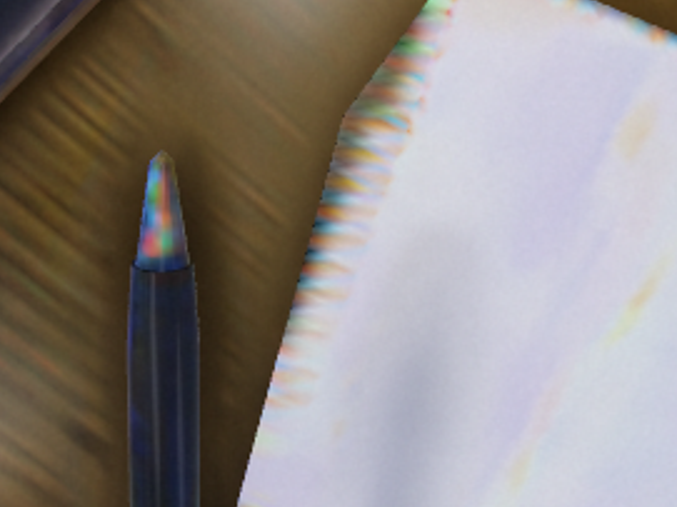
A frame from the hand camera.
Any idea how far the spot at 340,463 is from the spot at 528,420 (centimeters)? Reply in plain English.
Measured in 3D, the distance from the spot at 340,463 to the spot at 528,420 is 3.4 centimeters.
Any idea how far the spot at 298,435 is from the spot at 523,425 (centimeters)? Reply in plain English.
Measured in 3D, the distance from the spot at 298,435 to the spot at 523,425 is 4.0 centimeters.
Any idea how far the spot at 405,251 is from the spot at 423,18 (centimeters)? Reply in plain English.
Measured in 3D, the distance from the spot at 405,251 to the spot at 423,18 is 3.9 centimeters.
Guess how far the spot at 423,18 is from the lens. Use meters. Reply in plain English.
The estimated depth of the spot at 423,18 from the camera is 0.109 meters.
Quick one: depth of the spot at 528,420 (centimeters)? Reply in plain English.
Measured from the camera, the spot at 528,420 is 13.6 centimeters away.
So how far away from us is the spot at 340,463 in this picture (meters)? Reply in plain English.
The range from the camera to the spot at 340,463 is 0.132 meters.
